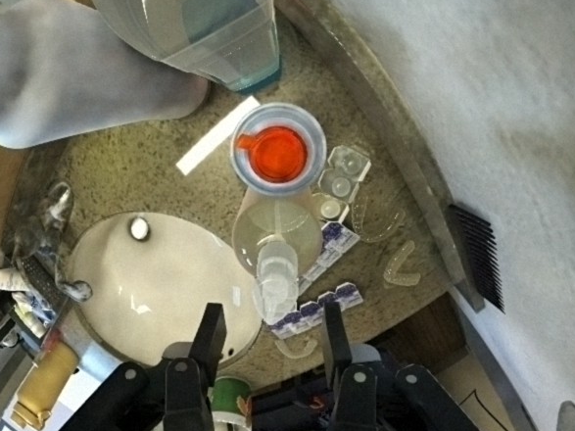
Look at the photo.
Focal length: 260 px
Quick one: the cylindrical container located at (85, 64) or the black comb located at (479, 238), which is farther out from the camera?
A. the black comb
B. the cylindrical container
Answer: A.
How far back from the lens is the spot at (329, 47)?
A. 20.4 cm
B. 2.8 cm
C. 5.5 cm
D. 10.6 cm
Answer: A.
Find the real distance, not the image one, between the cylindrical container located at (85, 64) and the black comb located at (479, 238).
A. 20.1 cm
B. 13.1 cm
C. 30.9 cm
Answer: C.
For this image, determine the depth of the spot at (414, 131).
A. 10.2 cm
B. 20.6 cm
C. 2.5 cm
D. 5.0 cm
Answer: B.
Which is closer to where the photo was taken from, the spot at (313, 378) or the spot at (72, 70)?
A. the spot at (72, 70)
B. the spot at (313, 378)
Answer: A.
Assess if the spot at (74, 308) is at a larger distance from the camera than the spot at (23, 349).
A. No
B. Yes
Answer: A.
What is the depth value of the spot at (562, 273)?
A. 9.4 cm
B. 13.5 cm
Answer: A.
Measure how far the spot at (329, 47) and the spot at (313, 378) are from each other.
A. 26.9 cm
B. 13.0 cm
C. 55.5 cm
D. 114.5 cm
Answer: C.
